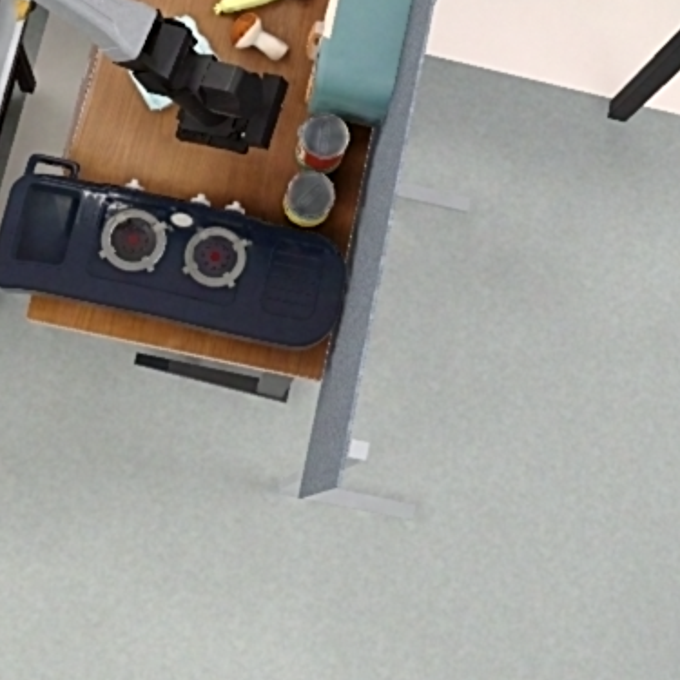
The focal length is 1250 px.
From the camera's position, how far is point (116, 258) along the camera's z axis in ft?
5.444

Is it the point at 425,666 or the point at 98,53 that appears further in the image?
the point at 425,666

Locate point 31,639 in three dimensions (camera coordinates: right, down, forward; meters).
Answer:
(-0.543, 0.526, 2.275)

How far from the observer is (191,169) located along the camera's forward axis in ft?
5.699

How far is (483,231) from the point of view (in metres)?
2.483

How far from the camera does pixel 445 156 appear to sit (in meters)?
2.498

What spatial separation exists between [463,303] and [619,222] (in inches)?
14.64

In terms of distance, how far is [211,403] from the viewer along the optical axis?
237.2 centimetres

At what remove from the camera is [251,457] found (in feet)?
7.761

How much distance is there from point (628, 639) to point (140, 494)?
3.133 feet

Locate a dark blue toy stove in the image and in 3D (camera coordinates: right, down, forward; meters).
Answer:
[303, 272], at (-0.049, -0.091, 1.691)

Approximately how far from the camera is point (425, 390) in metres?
2.422

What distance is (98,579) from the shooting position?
2303 mm

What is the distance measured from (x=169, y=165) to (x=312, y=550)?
0.903m

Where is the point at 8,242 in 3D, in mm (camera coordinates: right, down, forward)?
(-434, -129, 1648)

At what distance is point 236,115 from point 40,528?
3.621 ft

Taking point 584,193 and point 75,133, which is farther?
point 584,193

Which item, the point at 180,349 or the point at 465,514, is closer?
the point at 180,349
